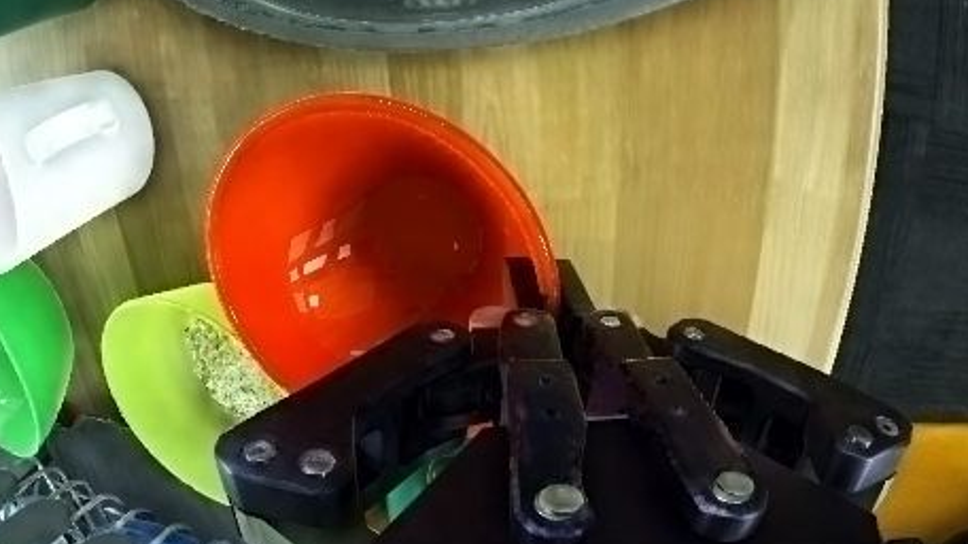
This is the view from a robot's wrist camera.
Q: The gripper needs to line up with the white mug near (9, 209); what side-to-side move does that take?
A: 22.9 centimeters to the left
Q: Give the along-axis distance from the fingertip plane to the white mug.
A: 6.0 centimeters
